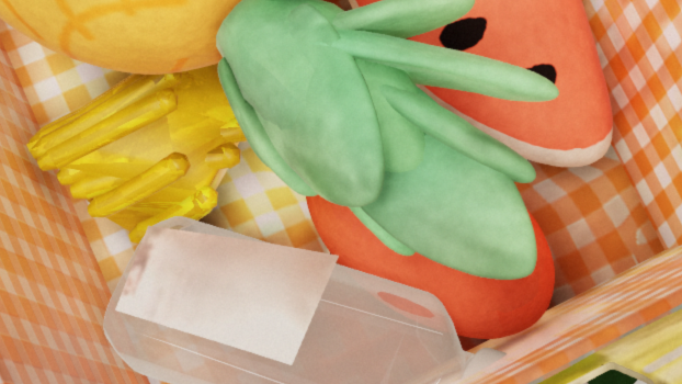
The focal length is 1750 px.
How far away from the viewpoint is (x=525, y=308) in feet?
1.257

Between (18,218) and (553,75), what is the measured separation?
124 mm

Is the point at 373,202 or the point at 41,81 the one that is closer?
the point at 373,202

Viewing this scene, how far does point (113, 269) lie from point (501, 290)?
9.6 centimetres

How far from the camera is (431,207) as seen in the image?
1.111 feet

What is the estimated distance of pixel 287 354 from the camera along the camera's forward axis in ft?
1.206

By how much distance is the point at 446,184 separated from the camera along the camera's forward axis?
0.339 meters

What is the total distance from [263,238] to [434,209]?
0.290 feet

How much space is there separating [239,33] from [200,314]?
65mm

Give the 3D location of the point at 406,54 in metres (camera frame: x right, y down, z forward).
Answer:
(0.013, -0.026, 0.336)

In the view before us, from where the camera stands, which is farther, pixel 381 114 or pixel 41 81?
pixel 41 81

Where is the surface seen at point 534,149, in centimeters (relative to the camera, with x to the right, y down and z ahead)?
(4.5, -1.0, 40.7)

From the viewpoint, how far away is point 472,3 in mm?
349

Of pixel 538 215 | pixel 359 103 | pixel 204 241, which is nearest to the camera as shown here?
pixel 359 103

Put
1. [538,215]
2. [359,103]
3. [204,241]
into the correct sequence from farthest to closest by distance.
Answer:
[538,215] → [204,241] → [359,103]

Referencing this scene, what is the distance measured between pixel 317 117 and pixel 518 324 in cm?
7.7

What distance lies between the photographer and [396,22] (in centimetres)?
34.7

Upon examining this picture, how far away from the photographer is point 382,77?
0.342 meters

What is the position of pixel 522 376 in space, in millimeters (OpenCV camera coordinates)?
(33, 34, 319)

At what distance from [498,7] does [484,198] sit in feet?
0.227

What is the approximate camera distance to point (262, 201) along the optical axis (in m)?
0.421

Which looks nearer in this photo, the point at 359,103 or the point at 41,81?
the point at 359,103

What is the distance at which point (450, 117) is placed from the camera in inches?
13.37
